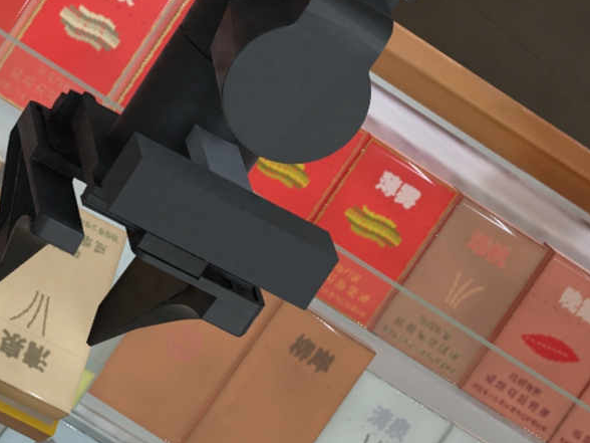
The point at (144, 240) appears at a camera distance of 5 feet.
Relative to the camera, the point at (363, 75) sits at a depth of 4 feet.
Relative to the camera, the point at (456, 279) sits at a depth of 6 feet.
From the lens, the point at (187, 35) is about 5 feet away.
